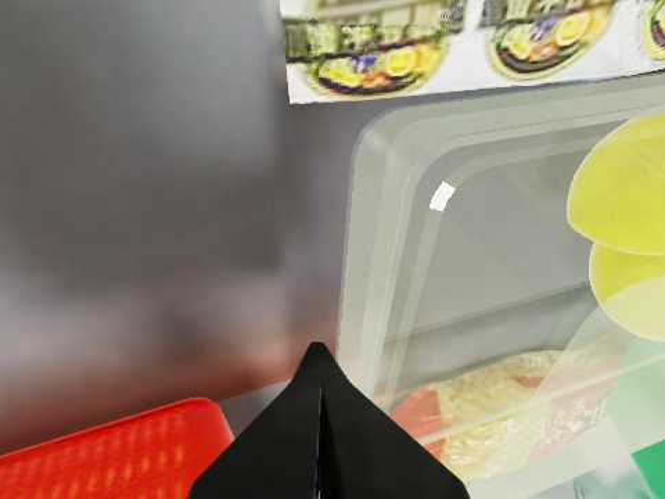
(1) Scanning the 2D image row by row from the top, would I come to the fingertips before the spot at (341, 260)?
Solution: no
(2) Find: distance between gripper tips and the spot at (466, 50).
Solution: around 11.0 cm
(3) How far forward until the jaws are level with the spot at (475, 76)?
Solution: around 3.7 cm
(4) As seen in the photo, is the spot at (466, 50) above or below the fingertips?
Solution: above
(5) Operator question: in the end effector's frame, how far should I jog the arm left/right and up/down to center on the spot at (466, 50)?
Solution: right: 4.7 cm and up: 9.4 cm
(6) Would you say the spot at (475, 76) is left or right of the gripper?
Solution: right
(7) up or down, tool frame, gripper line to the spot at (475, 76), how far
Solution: up: 8.6 cm
